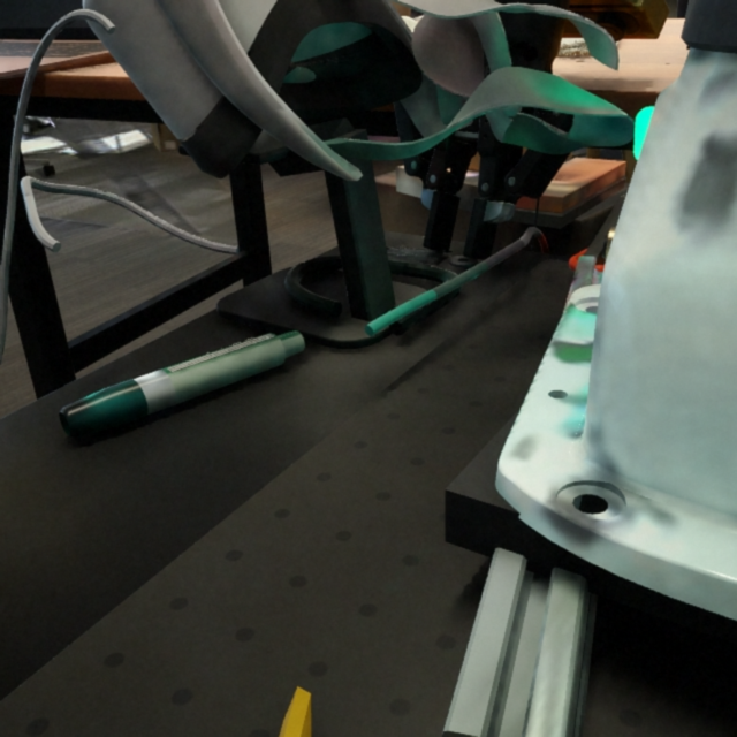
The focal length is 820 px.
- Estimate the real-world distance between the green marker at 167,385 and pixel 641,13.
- Approximately 37.8 centimeters
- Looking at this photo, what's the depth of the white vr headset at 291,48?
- Approximately 36.5 centimeters
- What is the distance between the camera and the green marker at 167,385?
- Approximately 37.0 centimeters
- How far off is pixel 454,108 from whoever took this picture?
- Approximately 47.8 centimeters
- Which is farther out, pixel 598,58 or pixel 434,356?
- Pixel 434,356
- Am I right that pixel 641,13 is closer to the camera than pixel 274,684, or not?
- No
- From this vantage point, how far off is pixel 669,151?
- Approximately 21.9 centimeters
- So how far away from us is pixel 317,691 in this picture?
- Approximately 21.4 centimeters
